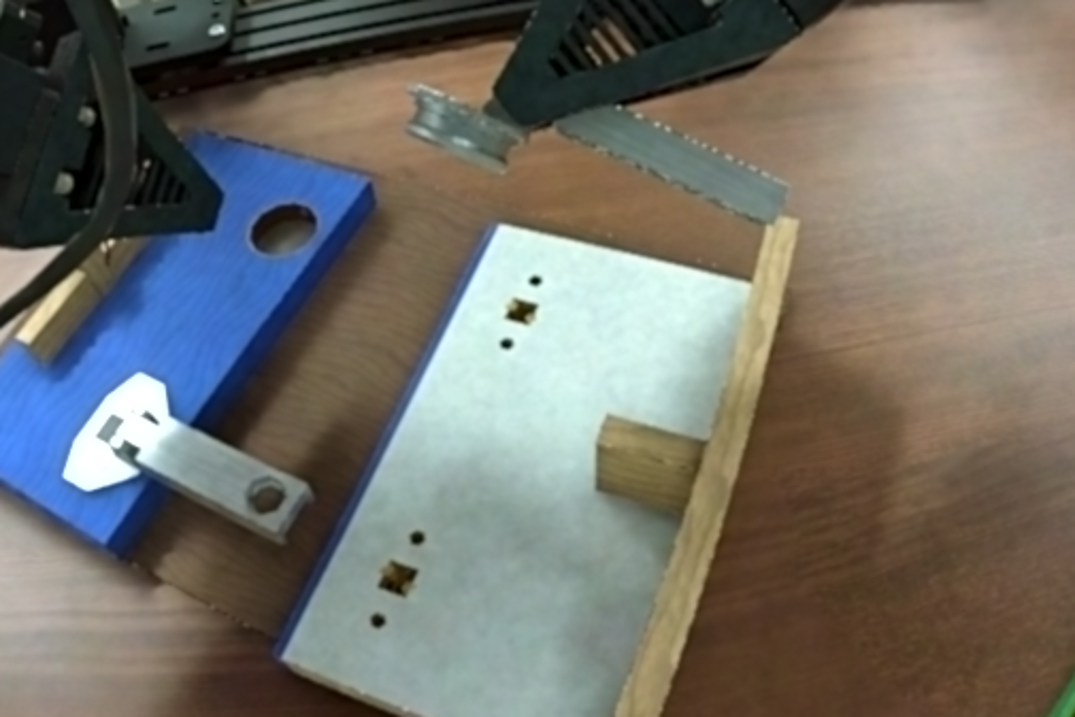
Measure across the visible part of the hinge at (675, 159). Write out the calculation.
Actual span: about 6.3 cm
Endpoints: (577, 114), (780, 207)
Span in pixels = sqrt((780 - 577)^2 + (207 - 114)^2) = 223 px
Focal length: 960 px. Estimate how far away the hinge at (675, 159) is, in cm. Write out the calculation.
Distance = focal length * actual span / span in pixels = 960 * 6.3 / 223 = 27.1 cm
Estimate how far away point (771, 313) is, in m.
0.322
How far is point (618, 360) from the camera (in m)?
0.373
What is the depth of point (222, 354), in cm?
40.6
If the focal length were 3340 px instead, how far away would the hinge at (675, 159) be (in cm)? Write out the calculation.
Distance = focal length * actual span / span in pixels = 3340 * 6.3 / 223 = 94.4 cm
